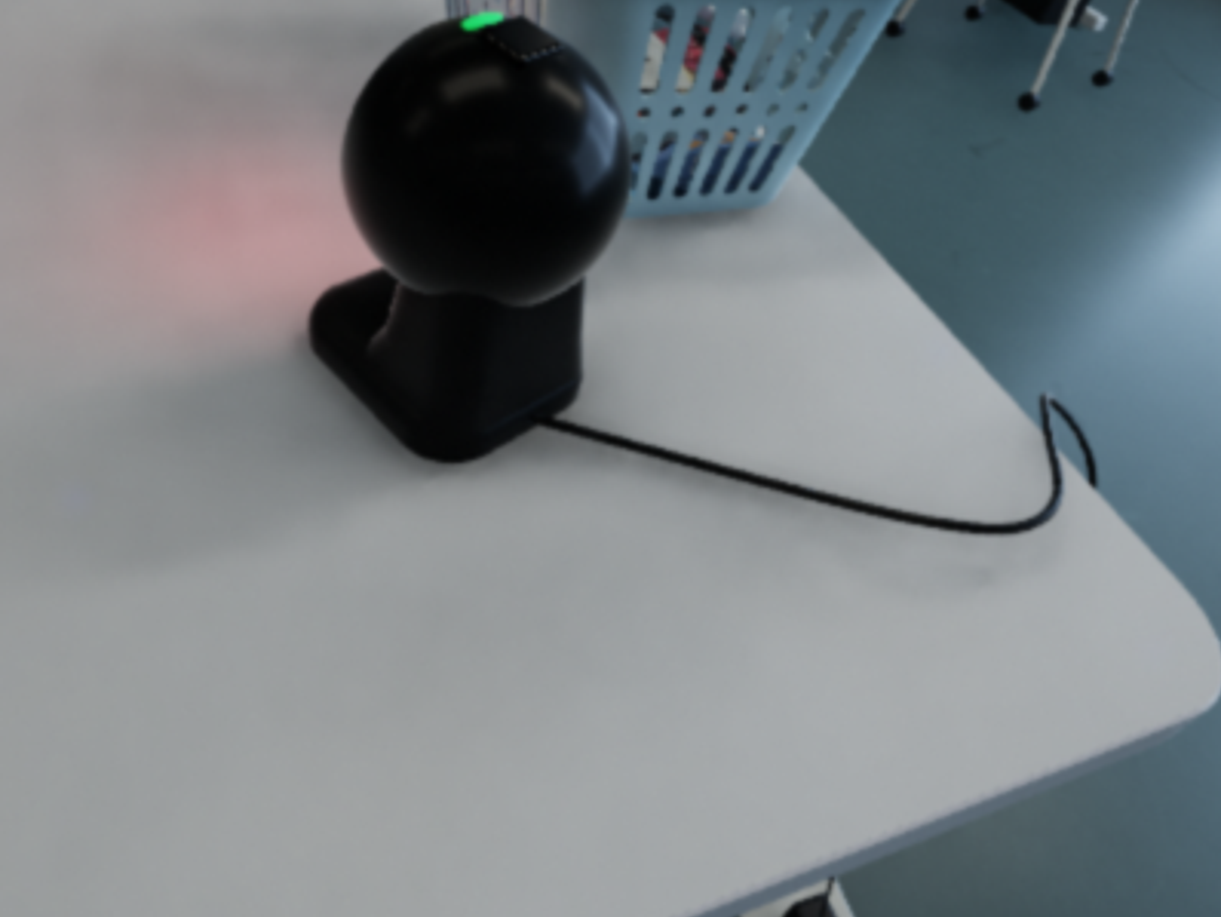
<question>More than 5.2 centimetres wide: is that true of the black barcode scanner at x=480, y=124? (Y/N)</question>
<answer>Y.</answer>
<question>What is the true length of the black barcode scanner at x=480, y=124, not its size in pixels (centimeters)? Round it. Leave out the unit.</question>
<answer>15</answer>
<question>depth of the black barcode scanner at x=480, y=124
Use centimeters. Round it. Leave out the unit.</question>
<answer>27</answer>
